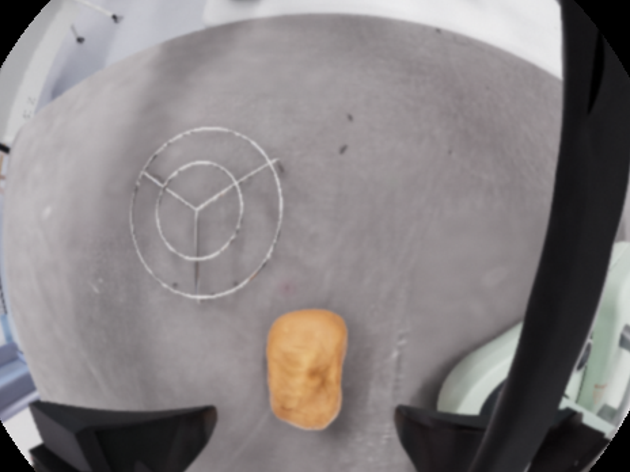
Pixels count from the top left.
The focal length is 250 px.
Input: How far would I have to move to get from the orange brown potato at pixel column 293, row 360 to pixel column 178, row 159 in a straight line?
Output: 16.8cm.
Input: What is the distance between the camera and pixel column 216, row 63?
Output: 16.9cm.
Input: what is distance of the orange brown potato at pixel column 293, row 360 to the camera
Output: 12.2cm.
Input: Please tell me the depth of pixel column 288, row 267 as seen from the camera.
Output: 17.0cm.
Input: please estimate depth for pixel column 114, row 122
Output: 16.8cm.
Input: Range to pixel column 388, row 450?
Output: 17.2cm.
